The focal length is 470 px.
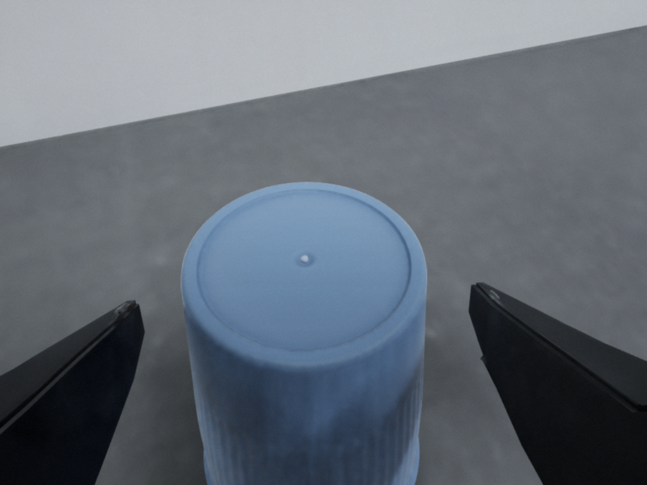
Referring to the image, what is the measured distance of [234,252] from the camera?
0.112m

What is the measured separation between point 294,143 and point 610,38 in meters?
0.399

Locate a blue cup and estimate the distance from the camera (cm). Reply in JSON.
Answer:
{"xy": [306, 305], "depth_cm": 10.1}

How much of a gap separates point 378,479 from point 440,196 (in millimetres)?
249

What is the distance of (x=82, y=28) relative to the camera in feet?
1.179

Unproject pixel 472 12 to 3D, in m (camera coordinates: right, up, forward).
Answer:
(0.149, 0.231, 0.474)

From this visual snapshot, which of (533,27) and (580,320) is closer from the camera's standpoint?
(580,320)

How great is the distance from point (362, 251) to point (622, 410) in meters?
0.059

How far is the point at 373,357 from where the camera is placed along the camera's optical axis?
0.095 m

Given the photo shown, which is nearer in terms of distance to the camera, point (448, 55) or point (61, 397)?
point (61, 397)

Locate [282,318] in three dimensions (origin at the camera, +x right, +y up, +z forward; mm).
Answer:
(-9, -16, 99)

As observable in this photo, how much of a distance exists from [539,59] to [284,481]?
1.678ft

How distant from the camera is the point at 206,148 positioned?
0.389 metres

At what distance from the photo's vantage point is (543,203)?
0.344 meters

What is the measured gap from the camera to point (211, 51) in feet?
1.333

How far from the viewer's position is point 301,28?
421 millimetres

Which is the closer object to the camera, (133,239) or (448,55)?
(133,239)

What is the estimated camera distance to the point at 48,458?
0.277ft
